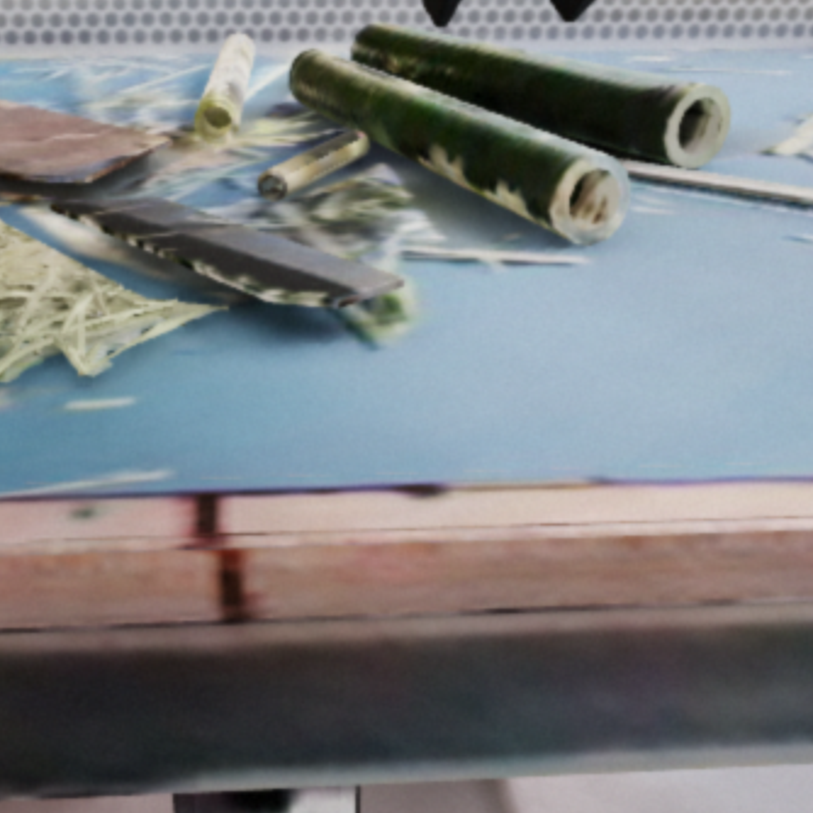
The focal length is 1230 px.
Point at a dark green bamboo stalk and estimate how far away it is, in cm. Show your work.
Pixel: (441, 135)
Edge pixels: (440, 175), (474, 107)
Size in pixels = √((474 − 440)² + (175 − 107)²) = 76 px
Actual size ≈ 2.6 cm
Depth = focal length × actual size ÷ size in pixels = 1230 × 2.6 ÷ 76 = 42.1 cm
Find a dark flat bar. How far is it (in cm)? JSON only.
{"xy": [283, 268], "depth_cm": 30.2}
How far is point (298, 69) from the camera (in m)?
0.549
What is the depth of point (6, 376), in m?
0.267
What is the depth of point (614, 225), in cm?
36.1
